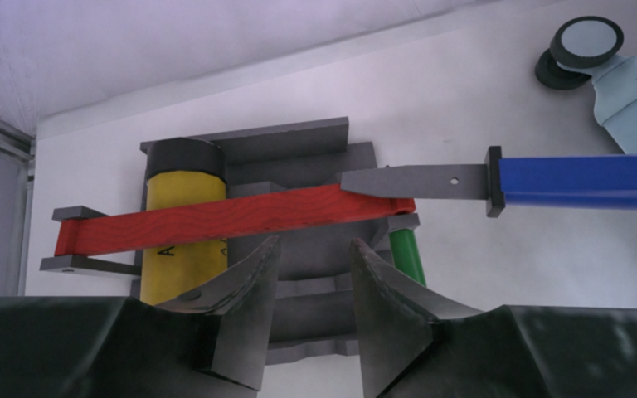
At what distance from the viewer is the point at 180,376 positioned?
0.154ft

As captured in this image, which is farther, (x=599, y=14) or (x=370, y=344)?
(x=599, y=14)

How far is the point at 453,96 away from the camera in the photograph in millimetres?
318

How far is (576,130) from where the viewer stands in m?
0.29

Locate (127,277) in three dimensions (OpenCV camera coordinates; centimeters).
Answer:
(-16.6, 6.8, 23.7)

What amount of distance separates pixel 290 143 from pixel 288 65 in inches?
5.65

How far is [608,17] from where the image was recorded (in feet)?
1.14

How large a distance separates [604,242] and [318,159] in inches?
11.00

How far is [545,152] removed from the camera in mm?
287

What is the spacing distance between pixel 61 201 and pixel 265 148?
0.775ft

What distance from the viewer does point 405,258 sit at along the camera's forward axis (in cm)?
16.7

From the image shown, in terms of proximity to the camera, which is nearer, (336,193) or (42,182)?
(336,193)

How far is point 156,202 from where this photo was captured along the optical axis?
0.661ft

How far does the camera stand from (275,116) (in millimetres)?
321

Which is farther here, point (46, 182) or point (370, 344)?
point (46, 182)

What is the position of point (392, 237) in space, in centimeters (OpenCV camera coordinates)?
(4.8, 2.5, 17.6)

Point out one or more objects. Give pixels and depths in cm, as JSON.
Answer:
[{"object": "knife", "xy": [517, 174], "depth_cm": 13.5}, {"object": "light blue suitcase", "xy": [573, 60], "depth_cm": 27.3}]

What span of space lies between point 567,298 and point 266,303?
0.27 m
